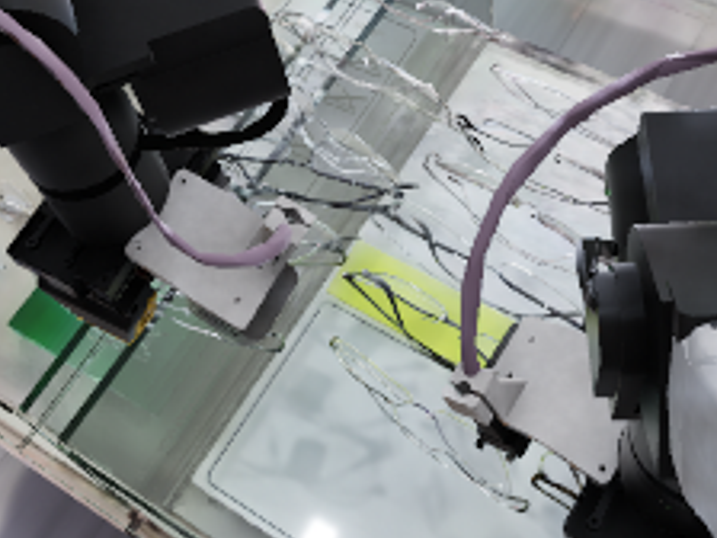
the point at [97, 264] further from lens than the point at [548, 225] no
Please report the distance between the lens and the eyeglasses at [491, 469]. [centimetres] It's roughly 59.2 cm from the lens.
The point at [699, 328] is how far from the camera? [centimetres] The depth is 27.3 cm.
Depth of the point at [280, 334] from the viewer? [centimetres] It's about 64.8 cm away.
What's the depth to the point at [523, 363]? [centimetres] It's roughly 49.5 cm from the lens.
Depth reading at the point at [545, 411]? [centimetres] Approximately 47.4 cm.
